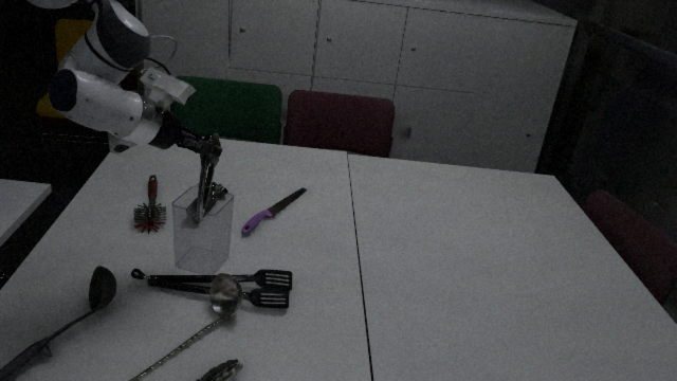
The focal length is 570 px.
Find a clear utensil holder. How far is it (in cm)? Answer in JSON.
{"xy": [202, 252], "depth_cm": 124.4}
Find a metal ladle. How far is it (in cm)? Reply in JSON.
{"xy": [232, 302], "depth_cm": 118.2}
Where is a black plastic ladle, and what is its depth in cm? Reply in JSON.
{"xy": [107, 287], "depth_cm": 109.2}
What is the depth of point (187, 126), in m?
2.466
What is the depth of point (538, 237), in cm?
162.4
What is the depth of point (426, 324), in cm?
122.3
